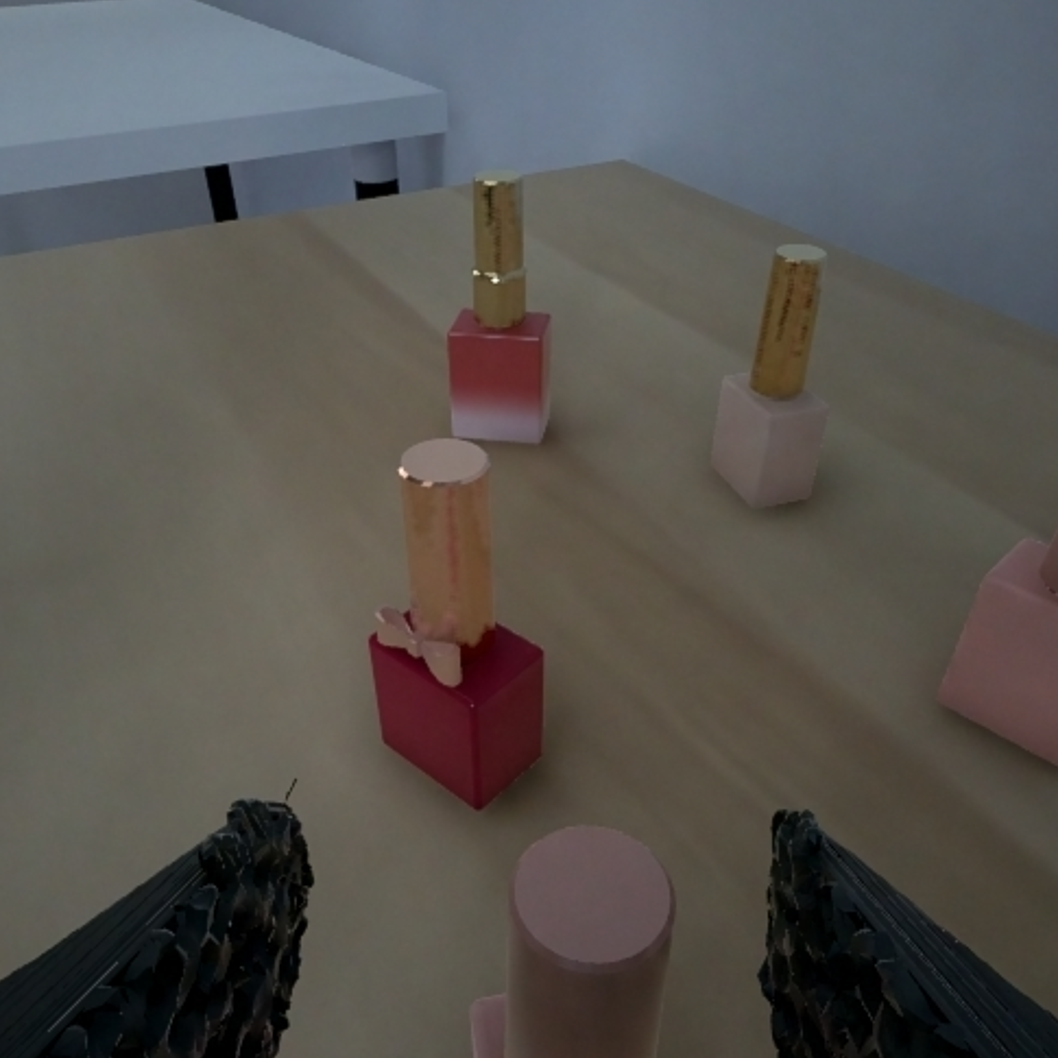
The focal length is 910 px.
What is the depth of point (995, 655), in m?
0.198
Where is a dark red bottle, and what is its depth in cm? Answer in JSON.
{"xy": [459, 738], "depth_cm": 18.1}
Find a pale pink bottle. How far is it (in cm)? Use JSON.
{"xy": [779, 459], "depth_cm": 27.1}
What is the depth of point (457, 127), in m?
0.833
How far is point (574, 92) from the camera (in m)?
0.647
